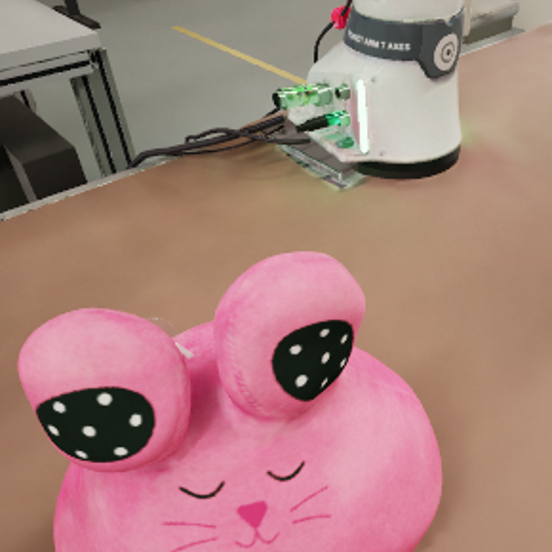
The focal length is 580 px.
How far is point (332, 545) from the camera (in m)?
0.247
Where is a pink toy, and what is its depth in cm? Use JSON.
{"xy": [294, 476], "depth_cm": 23.5}
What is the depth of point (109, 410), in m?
0.199
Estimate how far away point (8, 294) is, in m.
0.529
